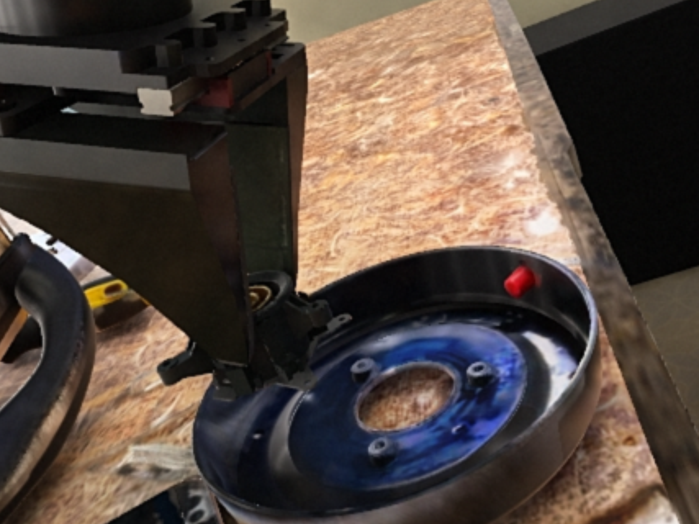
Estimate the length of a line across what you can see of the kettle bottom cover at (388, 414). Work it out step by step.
Real size ~ 14.4 cm
Edges: (219, 499), (597, 310)
Size in pixels = sqrt((597 - 219)**2 + (499 - 310)**2) = 423 px
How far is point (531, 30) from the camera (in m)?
2.06
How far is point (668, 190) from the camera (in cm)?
195.0
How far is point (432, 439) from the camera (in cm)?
25.9
